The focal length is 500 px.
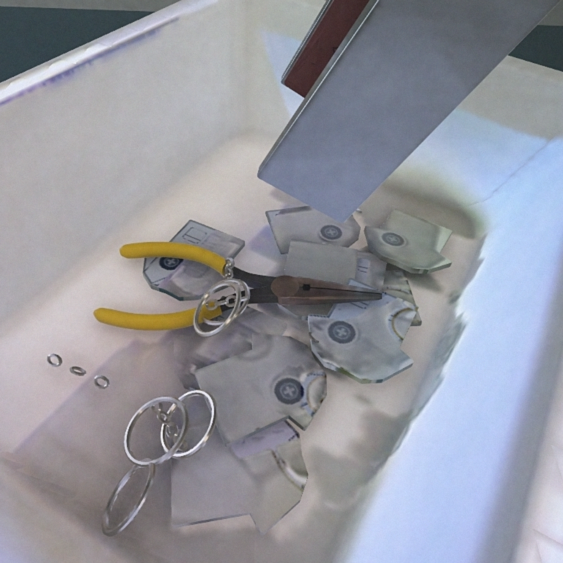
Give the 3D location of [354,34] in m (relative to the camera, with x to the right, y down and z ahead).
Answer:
(0.012, -0.040, 0.082)

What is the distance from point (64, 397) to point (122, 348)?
3.1 centimetres

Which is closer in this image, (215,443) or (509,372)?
(509,372)

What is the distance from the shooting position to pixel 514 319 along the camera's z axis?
0.178 meters

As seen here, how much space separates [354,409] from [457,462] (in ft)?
0.225

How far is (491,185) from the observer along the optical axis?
0.945ft

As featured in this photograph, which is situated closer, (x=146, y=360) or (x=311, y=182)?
(x=311, y=182)

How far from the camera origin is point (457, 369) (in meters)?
0.193

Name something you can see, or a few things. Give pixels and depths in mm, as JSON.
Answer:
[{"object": "pale grey card", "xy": [371, 356], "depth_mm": 215}, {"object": "needle nose pliers", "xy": [321, 291], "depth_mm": 231}]

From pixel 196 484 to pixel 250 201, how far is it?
0.559 feet

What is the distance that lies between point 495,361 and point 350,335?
0.067 m

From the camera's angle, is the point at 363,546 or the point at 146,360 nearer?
the point at 363,546

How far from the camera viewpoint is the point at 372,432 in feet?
0.674

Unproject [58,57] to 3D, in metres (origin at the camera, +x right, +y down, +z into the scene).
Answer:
(-0.105, -0.106, 0.236)

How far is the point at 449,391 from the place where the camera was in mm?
185

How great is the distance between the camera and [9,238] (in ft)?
0.726

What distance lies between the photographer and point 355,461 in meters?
0.197

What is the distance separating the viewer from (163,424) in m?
0.189
